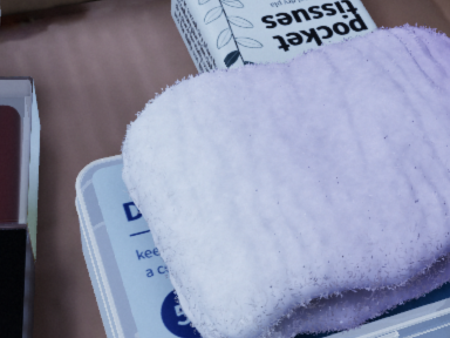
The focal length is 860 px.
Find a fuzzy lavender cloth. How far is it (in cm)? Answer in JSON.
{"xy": [256, 232], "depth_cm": 15.1}
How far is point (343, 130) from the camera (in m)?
0.17
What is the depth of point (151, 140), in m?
0.16
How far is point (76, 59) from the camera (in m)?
0.24
